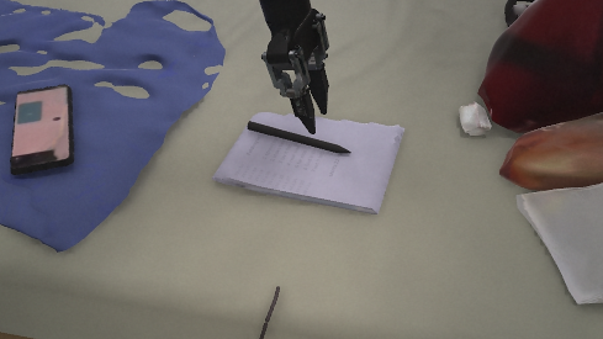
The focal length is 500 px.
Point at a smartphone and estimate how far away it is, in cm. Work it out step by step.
Pixel: (42, 116)
Opposite edges: (13, 129), (73, 129)
Apparent size = 73 - 13 = 60 px
Physical size: about 7.7 cm
Depth = focal length * physical size / apparent size = 500 * 7.7 / 60 = 64.2 cm
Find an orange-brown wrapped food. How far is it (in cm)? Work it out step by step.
Pixel: (576, 151)
Opposite edges: (557, 124), (573, 187)
Apparent size = sqrt((573 - 557)^2 + (187 - 124)^2) = 65 px
Physical size: about 8.1 cm
Depth = focal length * physical size / apparent size = 500 * 8.1 / 65 = 62.3 cm
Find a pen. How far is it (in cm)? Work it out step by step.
Pixel: (301, 138)
Opposite edges: (247, 124), (351, 152)
Apparent size = sqrt((351 - 247)^2 + (152 - 124)^2) = 108 px
Physical size: about 14.0 cm
Depth = focal length * physical size / apparent size = 500 * 14.0 / 108 = 64.8 cm
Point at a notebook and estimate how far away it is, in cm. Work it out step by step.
Pixel: (287, 171)
Opposite edges: (235, 142), (392, 170)
Apparent size = sqrt((392 - 235)^2 + (170 - 142)^2) = 159 px
Physical size: about 20.1 cm
Depth = focal length * physical size / apparent size = 500 * 20.1 / 159 = 63.2 cm
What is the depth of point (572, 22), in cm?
63.4
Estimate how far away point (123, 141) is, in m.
0.654
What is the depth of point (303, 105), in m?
0.554
